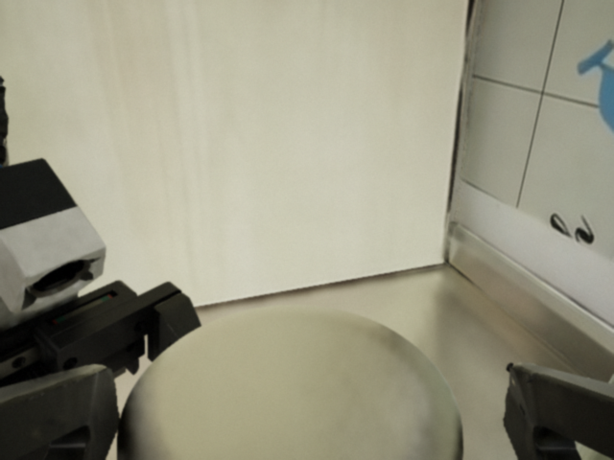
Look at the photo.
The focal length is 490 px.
I'd like the distance from the camera to the spot at pixel (302, 408).
A. 7.4 inches
B. 3.5 inches
B. 3.5 inches
The spot at pixel (324, 413) or the spot at pixel (234, 332), farther from camera?
A. the spot at pixel (324, 413)
B. the spot at pixel (234, 332)
B. the spot at pixel (234, 332)
From the camera, how far is the spot at pixel (423, 418)?
A. 6.4 inches
B. 3.4 inches
C. 1.8 inches
B. 3.4 inches
